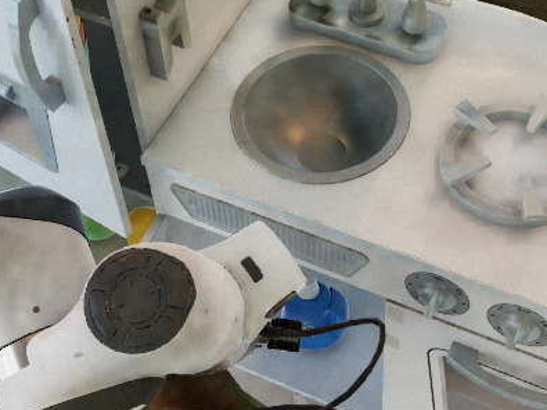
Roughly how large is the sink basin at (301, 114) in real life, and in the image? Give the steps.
Real size ≈ 16.6 cm
Edge pixels: (230, 115), (410, 115)
Size in pixels = 410 - 230 = 180 px
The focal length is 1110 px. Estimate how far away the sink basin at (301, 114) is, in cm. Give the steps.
Depth = focal length * real size / size in pixels = 1110 * 16.6 / 180 = 102.4 cm
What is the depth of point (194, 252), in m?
0.763
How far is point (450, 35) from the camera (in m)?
1.083
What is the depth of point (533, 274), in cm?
90.6
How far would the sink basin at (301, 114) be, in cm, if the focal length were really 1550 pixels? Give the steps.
Depth = focal length * real size / size in pixels = 1550 * 16.6 / 180 = 142.9 cm
